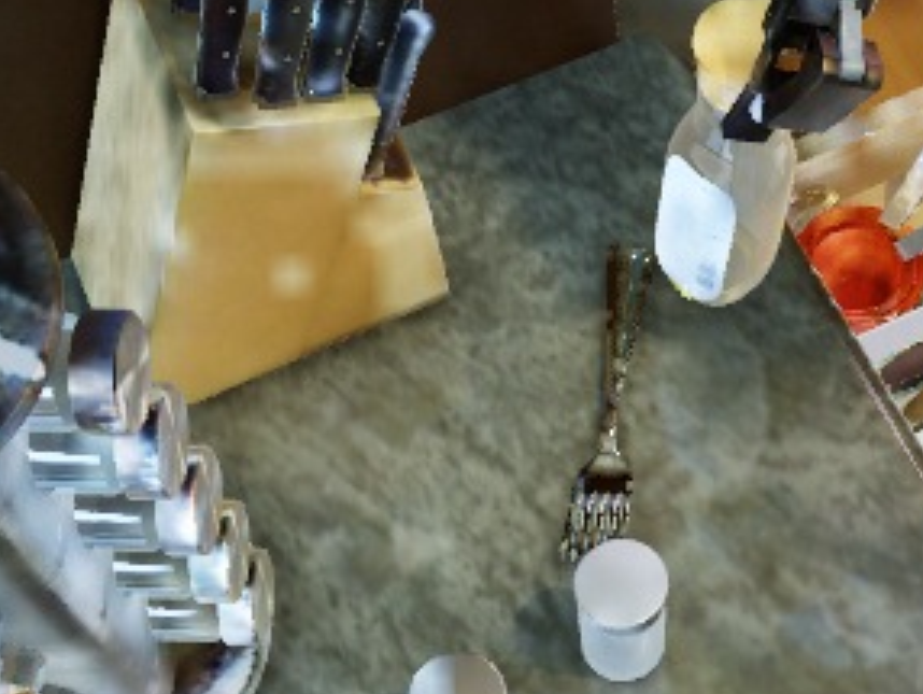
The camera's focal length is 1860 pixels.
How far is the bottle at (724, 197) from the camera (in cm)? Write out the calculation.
Physical span: about 6.2 cm
Opposite edges: (661, 184), (787, 211)
Span in pixels = sqrt((787 - 661)^2 + (211 - 184)^2) = 129 px
Distance from the camera = focal length * physical span / span in pixels = 1860 * 6.2 / 129 = 89.4 cm
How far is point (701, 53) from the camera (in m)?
0.794
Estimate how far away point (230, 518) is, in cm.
81.2
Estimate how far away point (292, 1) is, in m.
0.765
